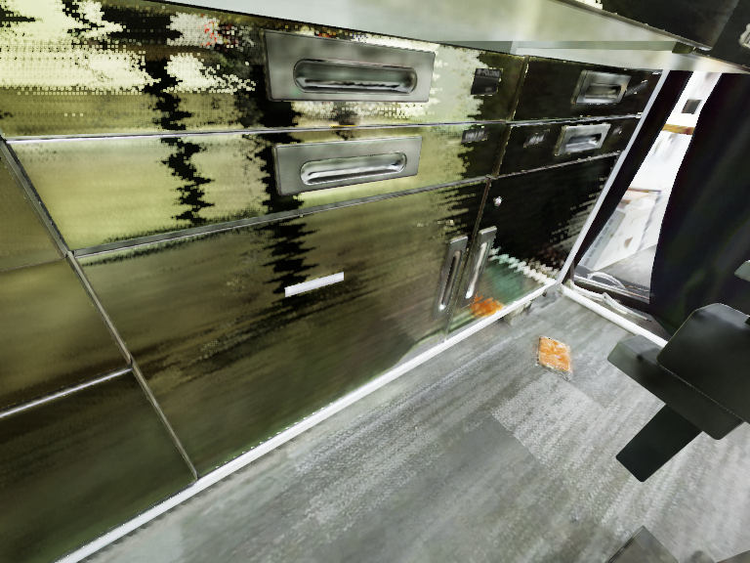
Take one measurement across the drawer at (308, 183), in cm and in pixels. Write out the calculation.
Actual size: about 53.9 cm
Edges: (36, 195), (485, 176)
Size in the image = sqrt((485 - 36)^2 + (195 - 176)^2) = 449 px
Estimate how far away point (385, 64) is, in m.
0.329
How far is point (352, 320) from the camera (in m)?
0.531
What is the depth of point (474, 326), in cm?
86.5
